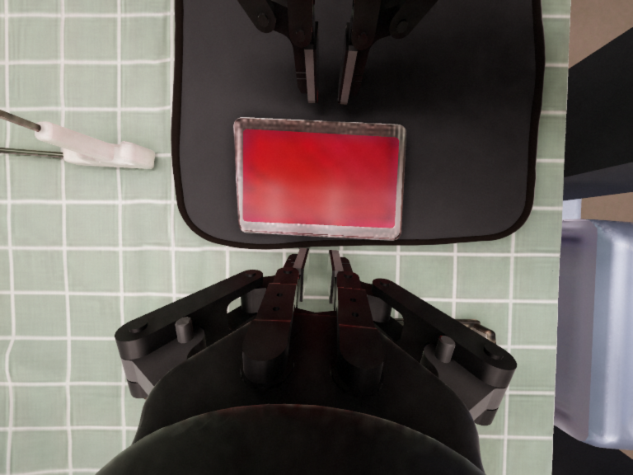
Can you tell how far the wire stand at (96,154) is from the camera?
15.3 cm
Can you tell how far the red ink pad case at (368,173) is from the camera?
16.0 cm
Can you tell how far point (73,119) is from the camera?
17.7 cm
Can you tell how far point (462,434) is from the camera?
4.8 cm
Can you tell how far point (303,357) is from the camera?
6.4 cm
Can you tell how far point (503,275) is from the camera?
17.6 cm
